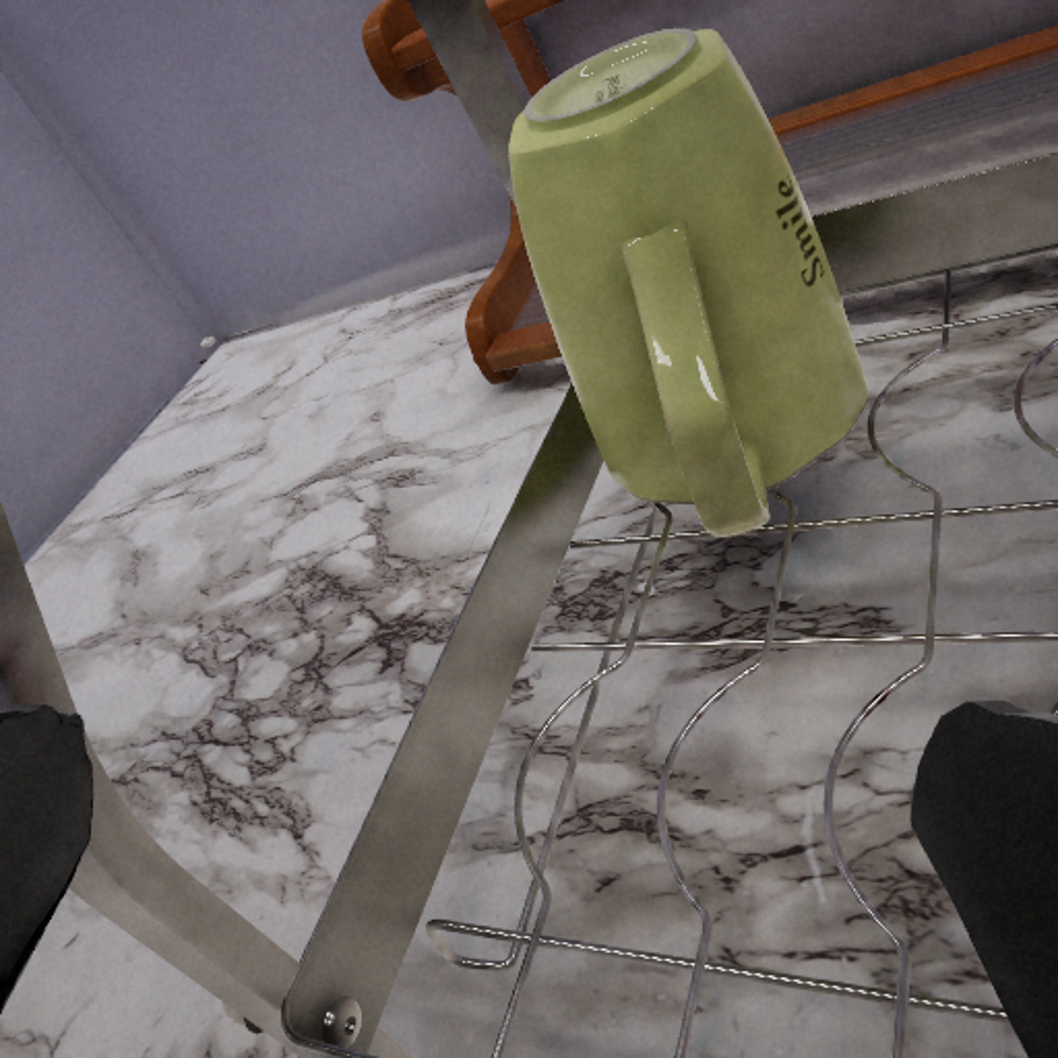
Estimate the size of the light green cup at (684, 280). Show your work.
Real size ≈ 13.1 cm
Edge pixels: (599, 53), (768, 504)
Size in the image = √((768 - 599)² + (504 - 53)²) = 482 px
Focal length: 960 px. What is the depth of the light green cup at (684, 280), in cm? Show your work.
Distance = focal length · real size / size in the image = 960 · 13.1 / 482 = 26.1 cm
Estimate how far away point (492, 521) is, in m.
0.423
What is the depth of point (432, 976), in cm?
27.1
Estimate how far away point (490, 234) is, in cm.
67.6
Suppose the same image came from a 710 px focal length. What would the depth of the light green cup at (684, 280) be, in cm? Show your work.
Distance = focal length · real size / size in the image = 710 · 13.1 / 482 = 19.3 cm
